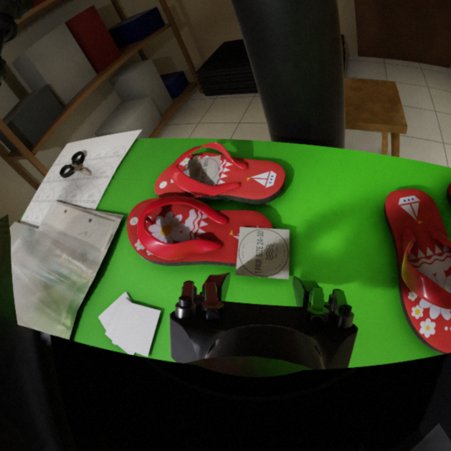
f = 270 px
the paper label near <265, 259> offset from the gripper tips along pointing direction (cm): 1.3
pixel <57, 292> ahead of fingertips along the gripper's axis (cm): 2.4
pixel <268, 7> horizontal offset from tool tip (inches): right 0.4
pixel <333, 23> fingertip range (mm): 292
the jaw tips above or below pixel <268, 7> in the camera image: below
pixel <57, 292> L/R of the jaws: left
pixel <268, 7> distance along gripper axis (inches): 0.3
